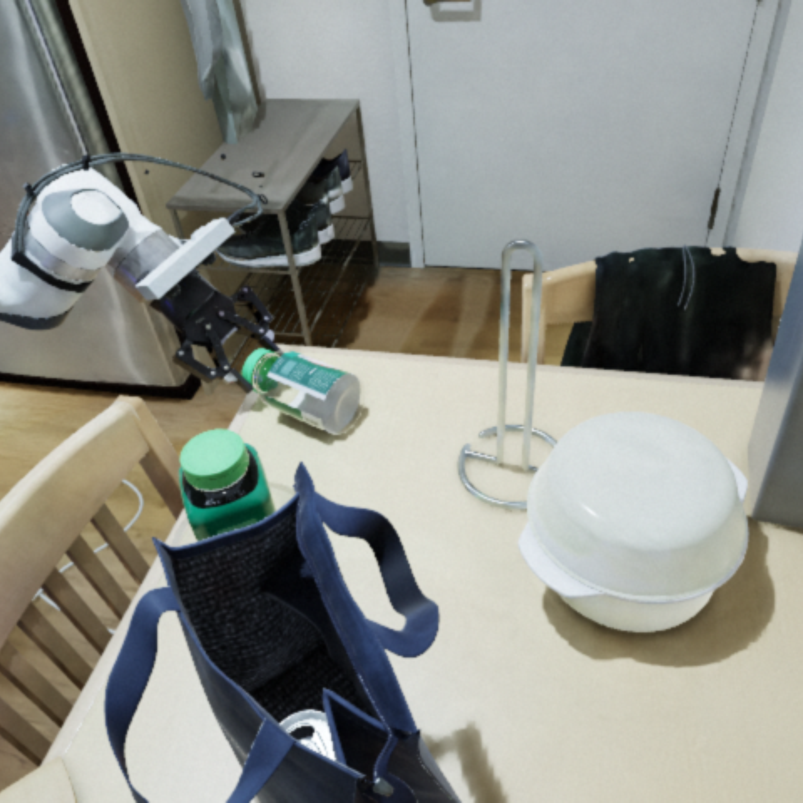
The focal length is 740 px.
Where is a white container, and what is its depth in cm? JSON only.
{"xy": [618, 608], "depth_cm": 69.2}
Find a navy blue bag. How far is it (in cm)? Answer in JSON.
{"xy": [283, 579], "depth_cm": 59.5}
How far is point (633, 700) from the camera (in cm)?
67.2
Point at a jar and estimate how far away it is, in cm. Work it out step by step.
Position in the image: (325, 400)
Edges: (254, 368), (361, 411)
Apparent span = √((361 − 254)² + (411 − 368)²) = 115 px
Real span ≈ 15.2 cm
Depth = focal length × real span / apparent span = 740 × 15.2 / 115 = 97.8 cm
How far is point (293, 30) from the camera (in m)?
2.24
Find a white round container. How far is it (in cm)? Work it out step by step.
Position in the image: (654, 532)
Edges: (527, 506), (742, 506)
Apparent span = 742 − 527 = 215 px
Real span ≈ 19.2 cm
Depth = focal length × real span / apparent span = 740 × 19.2 / 215 = 66.1 cm
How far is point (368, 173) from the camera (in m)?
2.50
